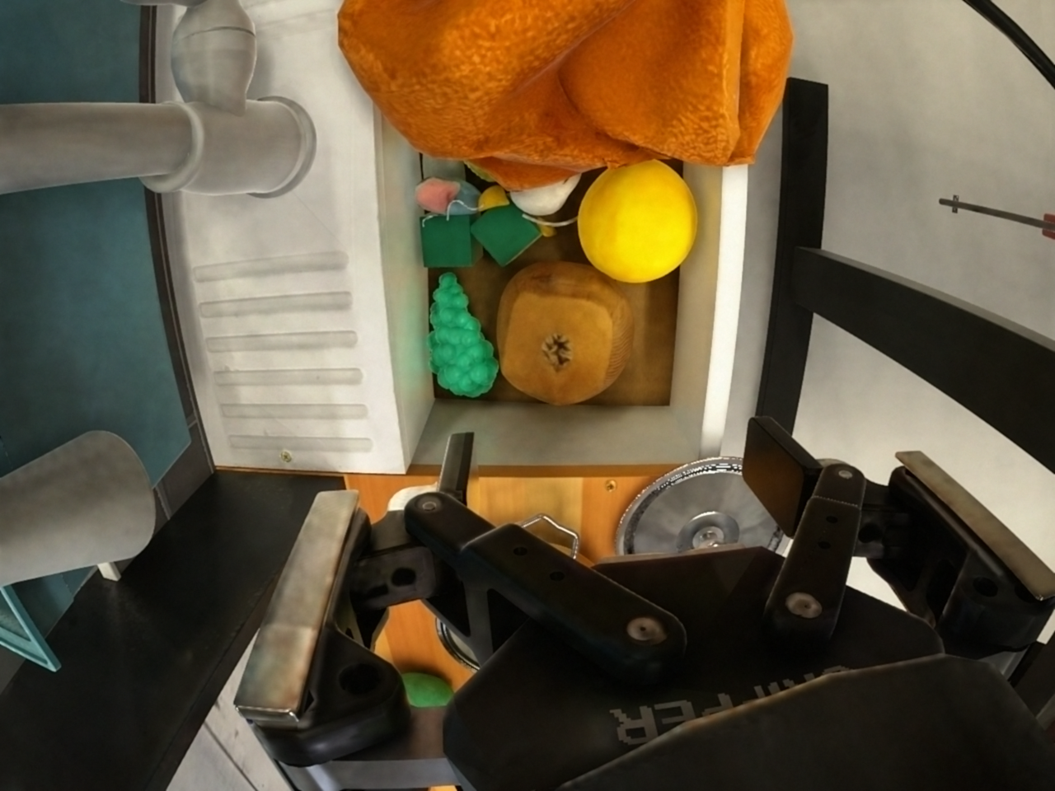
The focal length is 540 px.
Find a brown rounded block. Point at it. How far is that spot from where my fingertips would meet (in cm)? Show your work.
Where the fingertips would meet: pixel (610, 432), depth ≈ 17.0 cm
Brown rounded block: pixel (564, 309), depth ≈ 26.4 cm
Forward = object depth − fingertip depth = 26.4 − 17.0 = 9.4 cm
Right of the fingertips ≈ -0.8 cm
Down from the fingertips ≈ -5.5 cm
Straight-line distance = √(forward² + right² + down²) = √(9.4² + (-0.8)² + (-5.5)²) = 10.9 cm
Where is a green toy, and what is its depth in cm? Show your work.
Location: (451, 359)
Opposite edges: (433, 303), (480, 394)
Span in the image = √((480 − 433)² + (394 − 303)²) = 102 px
Physical span ≈ 6.1 cm
Distance = focal length × physical span ÷ span in the image = 540 × 6.1 ÷ 102 = 32.3 cm
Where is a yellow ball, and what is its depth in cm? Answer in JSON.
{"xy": [621, 232], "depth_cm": 24.0}
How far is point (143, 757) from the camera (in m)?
0.107
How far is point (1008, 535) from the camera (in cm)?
7.5
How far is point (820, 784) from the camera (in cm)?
2.8
